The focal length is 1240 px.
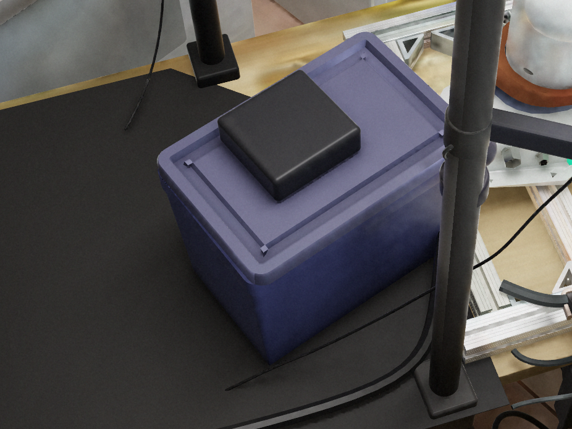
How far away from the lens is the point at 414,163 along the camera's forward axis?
1.332 m

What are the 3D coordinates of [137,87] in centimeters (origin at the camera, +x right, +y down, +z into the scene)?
(-20.4, -17.4, 170.3)

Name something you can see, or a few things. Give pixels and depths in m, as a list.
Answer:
- black box (306,126): 1.310 m

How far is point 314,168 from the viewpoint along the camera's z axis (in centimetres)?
129.9

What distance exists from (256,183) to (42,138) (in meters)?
0.456

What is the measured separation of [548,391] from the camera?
2.194m

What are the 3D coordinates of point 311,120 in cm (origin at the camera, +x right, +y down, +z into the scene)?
(2.7, -10.1, 131.4)

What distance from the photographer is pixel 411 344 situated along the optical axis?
1.466 meters

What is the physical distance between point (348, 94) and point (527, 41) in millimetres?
208

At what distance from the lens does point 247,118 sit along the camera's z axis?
1.320 metres

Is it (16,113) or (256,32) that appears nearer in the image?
(16,113)

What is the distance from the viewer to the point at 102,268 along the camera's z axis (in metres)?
1.548

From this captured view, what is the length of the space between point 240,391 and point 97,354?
0.589 feet

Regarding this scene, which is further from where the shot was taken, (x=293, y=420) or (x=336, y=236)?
(x=293, y=420)

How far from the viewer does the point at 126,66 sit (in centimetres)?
213.1

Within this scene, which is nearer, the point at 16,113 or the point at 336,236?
the point at 336,236

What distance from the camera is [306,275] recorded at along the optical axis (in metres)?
1.330

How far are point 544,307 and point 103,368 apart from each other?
1.724 ft
